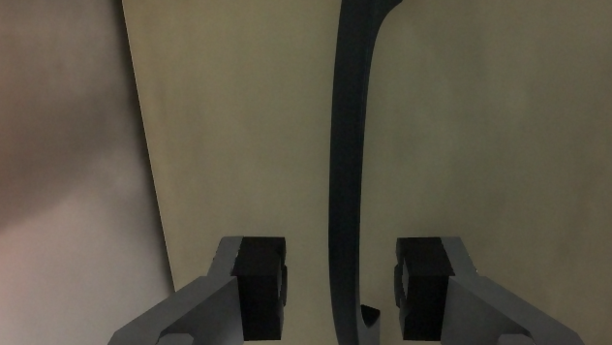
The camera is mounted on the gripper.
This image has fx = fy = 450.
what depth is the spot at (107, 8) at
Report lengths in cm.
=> 13.6 cm
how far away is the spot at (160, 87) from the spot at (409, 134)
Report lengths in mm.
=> 78 mm
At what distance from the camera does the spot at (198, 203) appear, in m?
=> 0.152 m
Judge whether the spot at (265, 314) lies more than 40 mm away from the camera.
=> yep
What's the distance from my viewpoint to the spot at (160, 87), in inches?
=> 5.5 in
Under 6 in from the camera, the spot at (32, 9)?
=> yep
